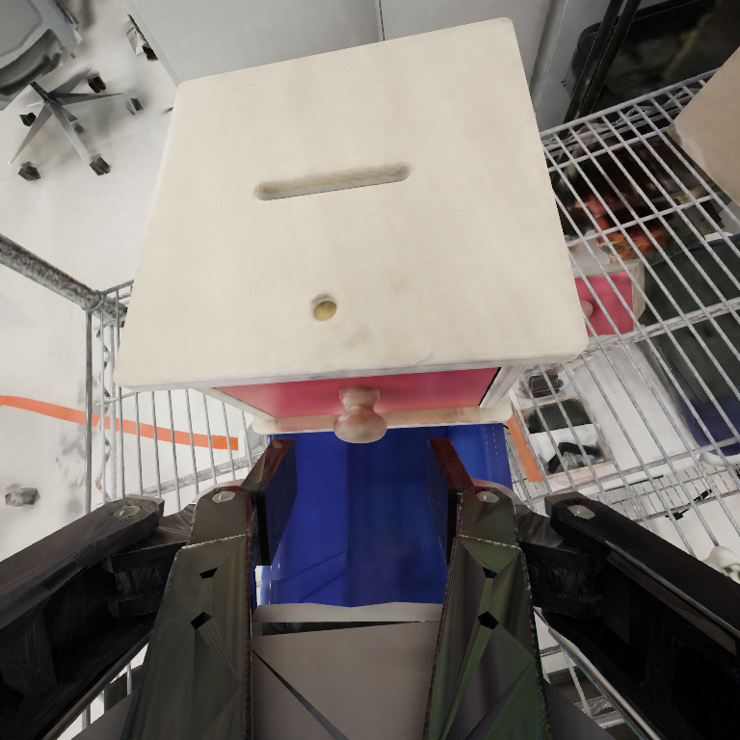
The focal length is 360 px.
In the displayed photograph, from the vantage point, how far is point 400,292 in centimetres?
11.2

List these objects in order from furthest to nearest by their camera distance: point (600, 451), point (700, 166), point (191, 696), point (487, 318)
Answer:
point (600, 451) > point (700, 166) > point (487, 318) > point (191, 696)

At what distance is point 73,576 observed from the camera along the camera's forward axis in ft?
0.206

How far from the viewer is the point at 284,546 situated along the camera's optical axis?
21.0 centimetres

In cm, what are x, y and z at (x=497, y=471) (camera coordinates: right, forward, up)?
(6.9, 19.3, -5.5)

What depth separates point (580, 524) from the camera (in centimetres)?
7.2

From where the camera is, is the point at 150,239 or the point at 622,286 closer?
the point at 150,239

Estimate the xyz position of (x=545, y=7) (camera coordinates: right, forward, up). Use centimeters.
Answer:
(42.4, 85.8, 87.6)

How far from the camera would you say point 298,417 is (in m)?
0.210

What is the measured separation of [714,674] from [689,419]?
79.5cm

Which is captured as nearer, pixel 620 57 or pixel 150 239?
pixel 150 239

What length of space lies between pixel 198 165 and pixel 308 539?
0.733 ft

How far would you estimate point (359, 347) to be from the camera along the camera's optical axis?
0.356 feet

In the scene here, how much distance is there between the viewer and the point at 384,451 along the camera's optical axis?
1.101ft

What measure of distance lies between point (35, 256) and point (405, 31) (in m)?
0.912

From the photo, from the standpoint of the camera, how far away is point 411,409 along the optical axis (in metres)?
0.199

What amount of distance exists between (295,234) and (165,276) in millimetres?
50
